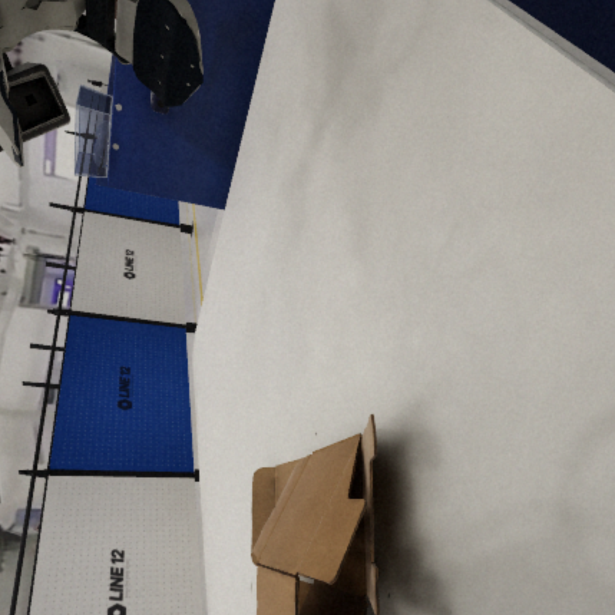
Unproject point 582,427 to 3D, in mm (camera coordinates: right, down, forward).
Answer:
(80, 36, 150)

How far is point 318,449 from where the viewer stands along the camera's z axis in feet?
1.021

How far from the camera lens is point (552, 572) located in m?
0.148

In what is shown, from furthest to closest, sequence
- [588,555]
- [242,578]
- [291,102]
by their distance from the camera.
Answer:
[291,102]
[242,578]
[588,555]

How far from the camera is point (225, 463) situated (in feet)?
1.800

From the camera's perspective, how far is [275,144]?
512 mm

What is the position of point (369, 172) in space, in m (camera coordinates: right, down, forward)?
(0.034, -0.073, 0.313)

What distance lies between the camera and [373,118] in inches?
12.52

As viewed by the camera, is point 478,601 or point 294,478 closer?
point 478,601

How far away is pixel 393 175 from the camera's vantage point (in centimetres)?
28.4

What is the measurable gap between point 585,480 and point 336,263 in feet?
0.710

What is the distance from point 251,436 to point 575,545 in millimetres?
353

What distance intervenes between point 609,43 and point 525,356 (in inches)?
30.30

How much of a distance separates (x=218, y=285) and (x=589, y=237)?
0.576 m

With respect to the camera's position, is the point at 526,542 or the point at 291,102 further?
the point at 291,102

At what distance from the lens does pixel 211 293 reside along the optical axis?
74.6cm

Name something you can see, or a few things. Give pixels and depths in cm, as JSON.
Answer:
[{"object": "clear plastic box", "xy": [99, 112], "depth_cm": 65.9}, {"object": "brown cardboard carton", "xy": [313, 505], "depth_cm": 25.4}]

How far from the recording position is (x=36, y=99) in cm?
36.7
